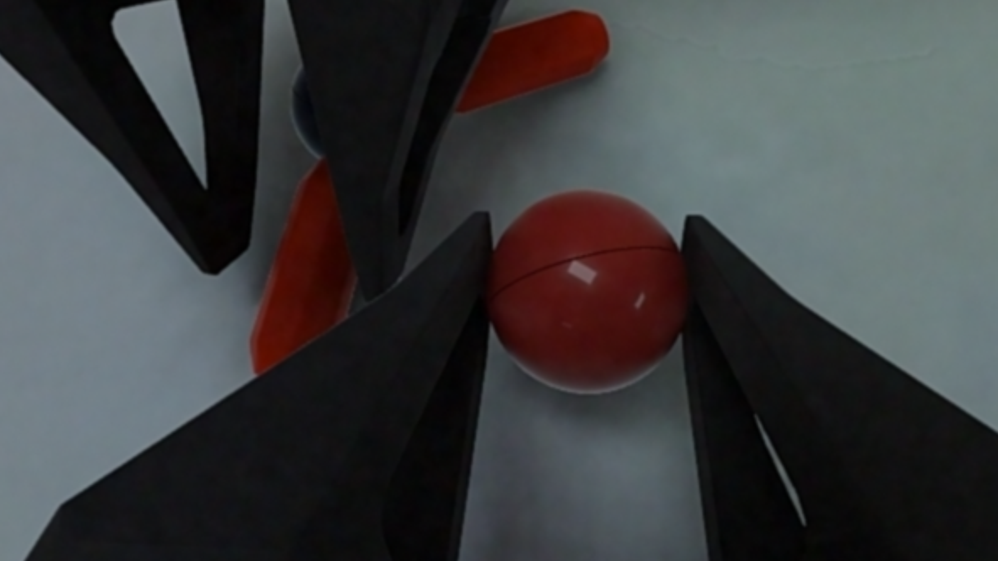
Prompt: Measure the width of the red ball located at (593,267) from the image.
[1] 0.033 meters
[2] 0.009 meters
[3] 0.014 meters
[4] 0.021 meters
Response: [1]

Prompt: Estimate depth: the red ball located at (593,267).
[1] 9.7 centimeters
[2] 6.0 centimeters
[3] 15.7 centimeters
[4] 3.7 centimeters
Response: [1]

